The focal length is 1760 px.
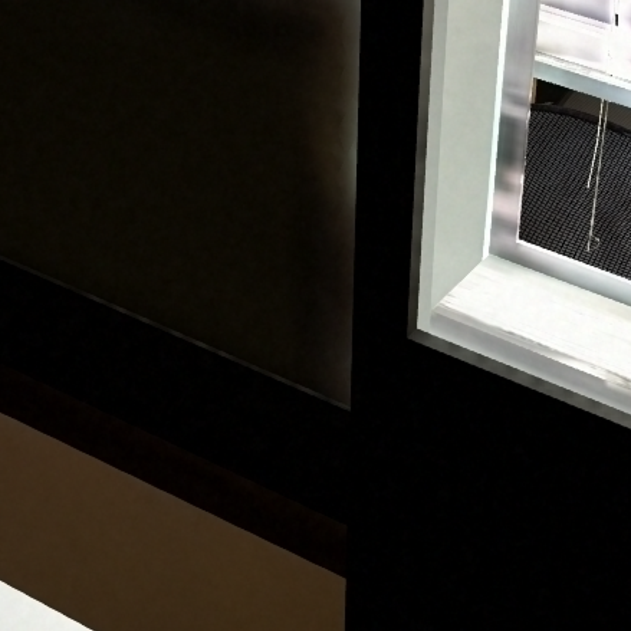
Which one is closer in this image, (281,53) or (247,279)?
(281,53)

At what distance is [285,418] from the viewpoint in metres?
2.380

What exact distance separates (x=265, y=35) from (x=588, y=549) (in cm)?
70.0

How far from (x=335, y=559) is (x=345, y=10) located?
78.2 centimetres

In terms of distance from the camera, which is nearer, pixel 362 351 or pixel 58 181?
pixel 362 351

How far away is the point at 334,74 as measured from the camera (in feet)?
6.648

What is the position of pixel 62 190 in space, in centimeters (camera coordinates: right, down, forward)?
(-34.7, -17.2, 241.5)

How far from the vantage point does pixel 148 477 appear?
98.28 inches

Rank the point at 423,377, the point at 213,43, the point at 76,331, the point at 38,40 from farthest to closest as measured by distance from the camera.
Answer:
the point at 76,331, the point at 38,40, the point at 213,43, the point at 423,377

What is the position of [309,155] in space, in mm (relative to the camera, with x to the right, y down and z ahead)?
(-7, -192, 2115)

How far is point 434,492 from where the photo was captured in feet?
6.778

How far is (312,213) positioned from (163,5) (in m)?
0.311

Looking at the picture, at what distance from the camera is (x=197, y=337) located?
7.907 feet

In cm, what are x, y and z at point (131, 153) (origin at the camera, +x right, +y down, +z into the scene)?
(-24.0, -21.2, 229.5)

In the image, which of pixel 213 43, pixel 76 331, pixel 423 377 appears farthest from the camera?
pixel 76 331

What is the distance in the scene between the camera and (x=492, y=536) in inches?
80.65

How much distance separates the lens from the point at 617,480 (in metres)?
1.889

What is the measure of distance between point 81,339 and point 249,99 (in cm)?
58.1

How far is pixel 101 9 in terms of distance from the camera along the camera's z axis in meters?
2.190

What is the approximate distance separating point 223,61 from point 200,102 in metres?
0.079

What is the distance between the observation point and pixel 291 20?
6.636 ft

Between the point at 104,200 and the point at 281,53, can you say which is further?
the point at 104,200

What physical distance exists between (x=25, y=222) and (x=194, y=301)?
11.82 inches
